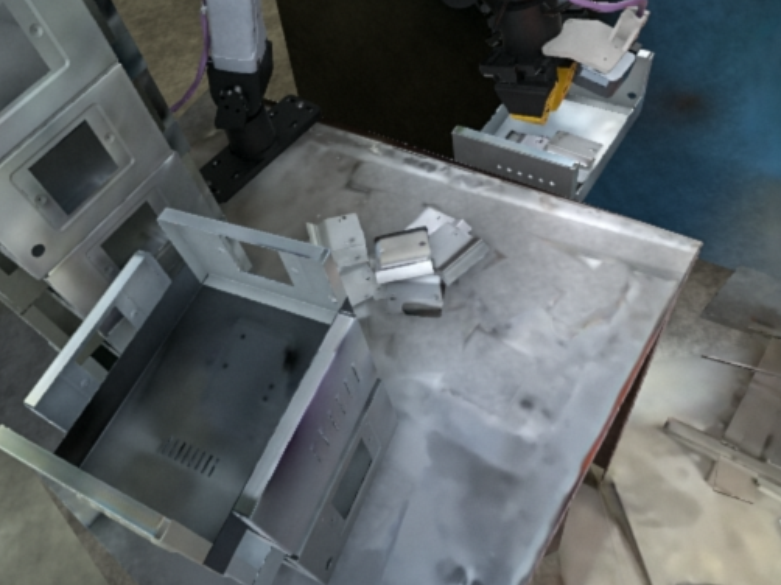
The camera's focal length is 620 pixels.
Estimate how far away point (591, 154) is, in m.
0.78
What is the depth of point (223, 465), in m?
0.45
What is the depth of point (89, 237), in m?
0.50
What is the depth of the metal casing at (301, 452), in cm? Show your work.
True span ≈ 15.3 cm
Endpoints: (259, 538), (362, 333)
Span in the image = sqrt((362 - 259)^2 + (538 - 333)^2) = 229 px
Depth = focal length * true span / span in the image = 620 * 15.3 / 229 = 41.4 cm
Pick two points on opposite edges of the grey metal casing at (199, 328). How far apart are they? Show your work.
True span ≈ 21.2 cm
Endpoints: (103, 513), (252, 228)
Span in the image = sqrt((252 - 103)^2 + (513 - 228)^2) = 322 px
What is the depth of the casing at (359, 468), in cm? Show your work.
True span ≈ 15.6 cm
Endpoints: (302, 573), (393, 406)
Span in the image = sqrt((393 - 302)^2 + (573 - 406)^2) = 190 px
Depth = focal length * true span / span in the image = 620 * 15.6 / 190 = 50.9 cm
